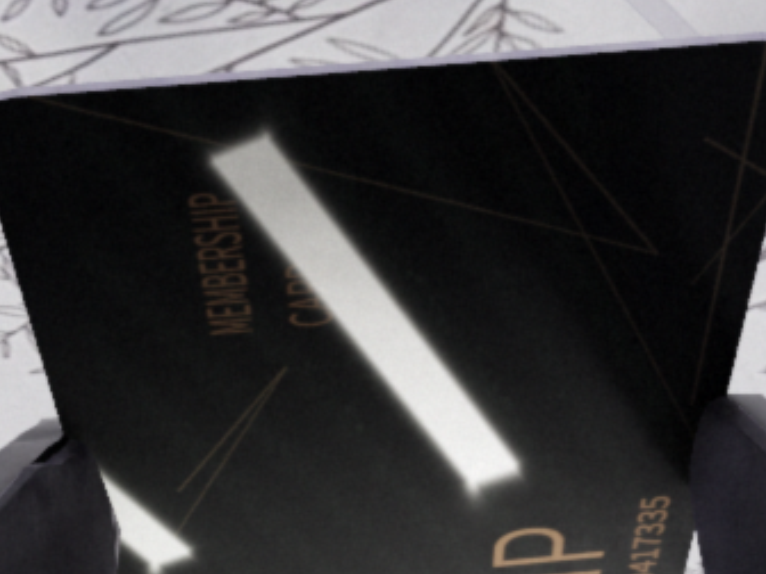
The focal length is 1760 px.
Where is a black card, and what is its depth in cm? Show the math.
Position in the image: (511, 340)
Edge pixels: (52, 396), (738, 345)
Size in the image = √((738 − 52)² + (396 − 345)²) = 688 px
True size ≈ 5.4 cm
Distance from the camera = focal length × true size / size in the image = 1760 × 5.4 / 688 = 13.8 cm
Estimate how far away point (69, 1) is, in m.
0.203
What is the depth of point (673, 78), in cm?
11.5
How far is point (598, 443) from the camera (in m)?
0.149
